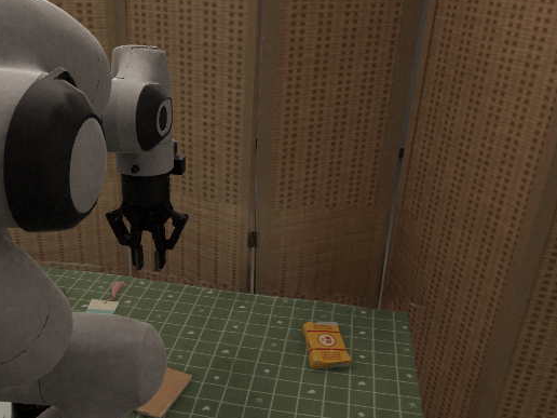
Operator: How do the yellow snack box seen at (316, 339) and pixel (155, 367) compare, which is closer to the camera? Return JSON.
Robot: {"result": "pixel (155, 367)"}
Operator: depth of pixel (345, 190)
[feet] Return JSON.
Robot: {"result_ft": 5.5}
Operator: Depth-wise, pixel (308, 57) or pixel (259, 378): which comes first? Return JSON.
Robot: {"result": "pixel (259, 378)"}
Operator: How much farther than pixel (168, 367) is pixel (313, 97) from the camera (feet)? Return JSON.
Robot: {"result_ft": 1.0}
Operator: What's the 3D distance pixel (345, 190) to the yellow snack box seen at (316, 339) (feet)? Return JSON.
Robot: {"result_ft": 1.7}
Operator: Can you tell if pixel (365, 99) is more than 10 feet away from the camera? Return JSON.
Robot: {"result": false}
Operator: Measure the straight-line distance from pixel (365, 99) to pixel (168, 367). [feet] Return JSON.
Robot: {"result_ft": 2.8}
